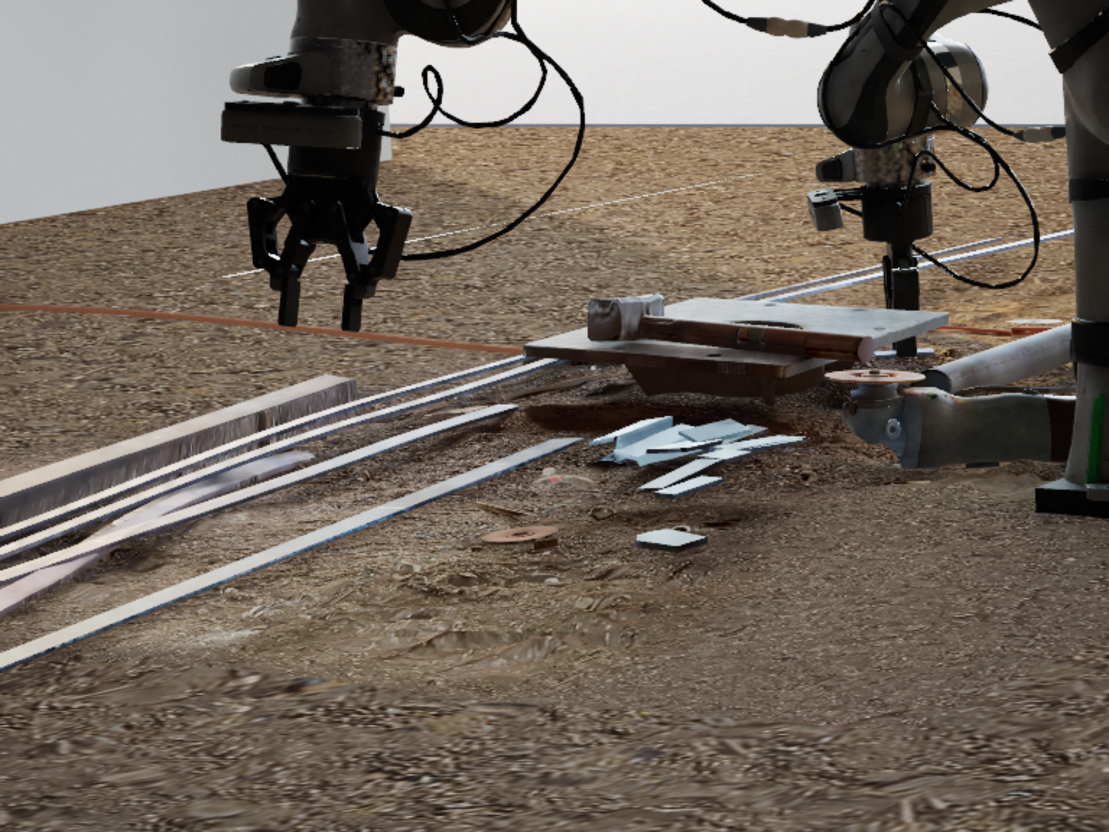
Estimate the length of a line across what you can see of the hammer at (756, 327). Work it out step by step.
Actual size: about 28.6 cm
Edge pixels: (587, 314), (871, 336)
Apparent size = sqrt((871 - 587)^2 + (336 - 314)^2) = 285 px
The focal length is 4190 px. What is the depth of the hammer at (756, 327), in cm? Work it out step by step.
Distance = focal length * actual size / apparent size = 4190 * 28.6 / 285 = 420.5 cm
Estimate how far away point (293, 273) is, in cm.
342.3
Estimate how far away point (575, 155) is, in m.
3.439
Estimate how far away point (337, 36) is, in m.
3.369
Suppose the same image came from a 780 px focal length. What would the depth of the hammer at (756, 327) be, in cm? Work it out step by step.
Distance = focal length * actual size / apparent size = 780 * 28.6 / 285 = 78.3 cm
